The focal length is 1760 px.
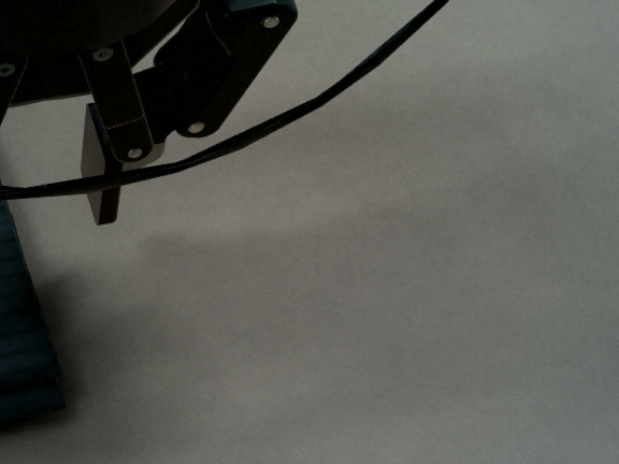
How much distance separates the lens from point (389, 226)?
23.33 inches

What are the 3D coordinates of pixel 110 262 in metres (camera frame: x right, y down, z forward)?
(-0.064, 0.010, 0.568)

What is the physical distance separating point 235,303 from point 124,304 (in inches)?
1.41

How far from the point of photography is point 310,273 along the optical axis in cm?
57.5

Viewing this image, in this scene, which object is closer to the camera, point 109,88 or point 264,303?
point 109,88

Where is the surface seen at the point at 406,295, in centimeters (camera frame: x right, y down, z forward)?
(3.2, 2.1, 57.4)

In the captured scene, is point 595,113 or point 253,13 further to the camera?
point 595,113

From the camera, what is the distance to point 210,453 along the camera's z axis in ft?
1.719

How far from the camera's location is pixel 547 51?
26.04 inches

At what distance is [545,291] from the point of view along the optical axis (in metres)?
0.583

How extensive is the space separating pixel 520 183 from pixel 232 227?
0.105 m

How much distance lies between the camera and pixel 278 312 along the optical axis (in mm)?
564

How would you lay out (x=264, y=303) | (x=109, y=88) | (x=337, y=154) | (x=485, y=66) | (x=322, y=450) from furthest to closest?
1. (x=485, y=66)
2. (x=337, y=154)
3. (x=264, y=303)
4. (x=322, y=450)
5. (x=109, y=88)

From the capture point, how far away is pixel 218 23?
0.465 meters

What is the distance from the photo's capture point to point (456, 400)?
550mm

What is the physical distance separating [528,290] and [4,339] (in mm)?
174

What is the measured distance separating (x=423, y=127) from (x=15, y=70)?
21.5 cm

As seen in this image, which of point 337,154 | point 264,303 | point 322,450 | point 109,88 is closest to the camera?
point 109,88

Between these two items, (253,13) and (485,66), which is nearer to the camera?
(253,13)

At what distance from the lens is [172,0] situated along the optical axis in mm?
424

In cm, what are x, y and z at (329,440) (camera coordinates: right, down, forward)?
(0.6, 6.3, 53.4)

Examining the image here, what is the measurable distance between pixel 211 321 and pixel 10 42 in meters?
0.171

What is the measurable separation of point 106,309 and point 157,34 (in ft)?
0.404
